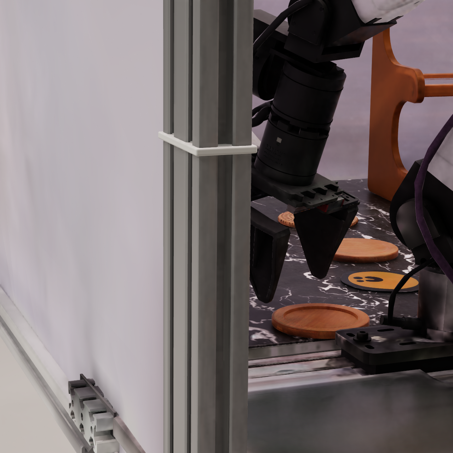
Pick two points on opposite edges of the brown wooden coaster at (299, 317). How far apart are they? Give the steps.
True size ≈ 8.9 cm
Edges: (271, 321), (369, 321)
Size in pixels = 369 − 271 = 98 px
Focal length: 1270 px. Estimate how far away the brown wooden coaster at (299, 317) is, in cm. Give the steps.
Depth = focal length × true size ÷ size in pixels = 1270 × 8.9 ÷ 98 = 115.3 cm
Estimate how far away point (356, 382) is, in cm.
102.5
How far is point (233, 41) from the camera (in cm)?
64.8
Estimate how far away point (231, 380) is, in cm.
68.7
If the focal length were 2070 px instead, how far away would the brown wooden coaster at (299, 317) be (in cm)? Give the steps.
Depth = focal length × true size ÷ size in pixels = 2070 × 8.9 ÷ 98 = 188.0 cm
